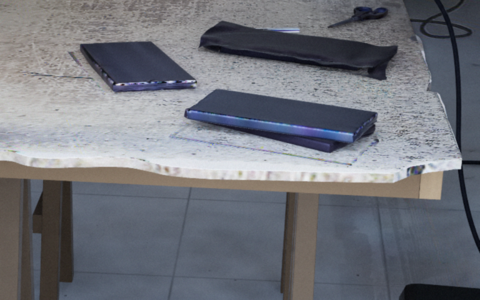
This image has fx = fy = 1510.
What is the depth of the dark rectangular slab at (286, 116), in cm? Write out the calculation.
Physical size ≈ 32.2 cm
Edges: (196, 103), (368, 128)
Size in pixels = √((368 − 196)² + (128 − 103)²) = 174 px
Distance = focal length × physical size ÷ size in pixels = 1510 × 32.2 ÷ 174 = 279.4 cm
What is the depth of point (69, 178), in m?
2.74
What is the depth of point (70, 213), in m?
4.05
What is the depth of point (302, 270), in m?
3.15
